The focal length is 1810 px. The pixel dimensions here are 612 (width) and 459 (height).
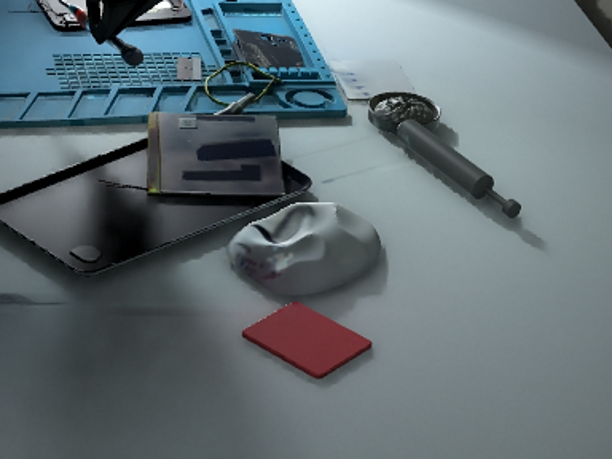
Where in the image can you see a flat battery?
[187, 161]

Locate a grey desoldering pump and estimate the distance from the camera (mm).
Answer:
[421,145], 1302 mm

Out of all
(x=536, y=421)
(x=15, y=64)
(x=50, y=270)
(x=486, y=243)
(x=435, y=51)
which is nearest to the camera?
(x=536, y=421)

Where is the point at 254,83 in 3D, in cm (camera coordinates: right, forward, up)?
(-3.9, 137.3, 11.0)

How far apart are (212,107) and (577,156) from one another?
27.3 cm

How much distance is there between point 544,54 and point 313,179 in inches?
12.36

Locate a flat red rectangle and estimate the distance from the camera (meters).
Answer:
(337, 346), 1.086 meters

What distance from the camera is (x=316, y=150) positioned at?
130.9cm

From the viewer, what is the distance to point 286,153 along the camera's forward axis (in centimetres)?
130.1

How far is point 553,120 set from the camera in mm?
1390

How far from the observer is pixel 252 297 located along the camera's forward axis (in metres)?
1.132

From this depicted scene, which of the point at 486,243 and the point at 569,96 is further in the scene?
the point at 569,96

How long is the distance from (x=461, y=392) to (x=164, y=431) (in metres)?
0.180

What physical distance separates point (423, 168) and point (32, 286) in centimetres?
32.2

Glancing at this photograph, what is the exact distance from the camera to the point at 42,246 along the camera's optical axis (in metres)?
1.146

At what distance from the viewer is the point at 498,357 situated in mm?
1099

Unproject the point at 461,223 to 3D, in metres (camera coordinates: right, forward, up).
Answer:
(0.106, 1.237, 0.004)

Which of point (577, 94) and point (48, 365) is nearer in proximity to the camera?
point (48, 365)

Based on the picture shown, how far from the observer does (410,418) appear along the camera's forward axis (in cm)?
103.7

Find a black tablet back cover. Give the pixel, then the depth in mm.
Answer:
(82, 231), 1175 mm

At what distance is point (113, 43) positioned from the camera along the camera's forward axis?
1.289 meters
